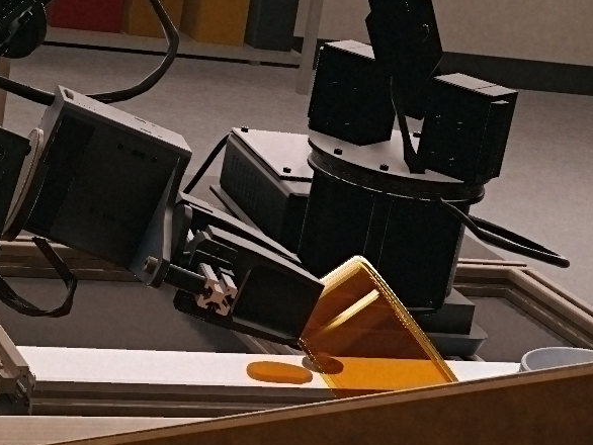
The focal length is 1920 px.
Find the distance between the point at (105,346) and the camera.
101.2 centimeters

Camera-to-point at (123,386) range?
90.8 centimeters

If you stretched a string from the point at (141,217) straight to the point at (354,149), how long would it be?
34.9 centimeters

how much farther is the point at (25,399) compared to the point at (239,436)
48.3 centimeters

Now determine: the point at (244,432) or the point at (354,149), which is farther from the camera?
the point at (354,149)

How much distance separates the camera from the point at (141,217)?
67.0 centimeters

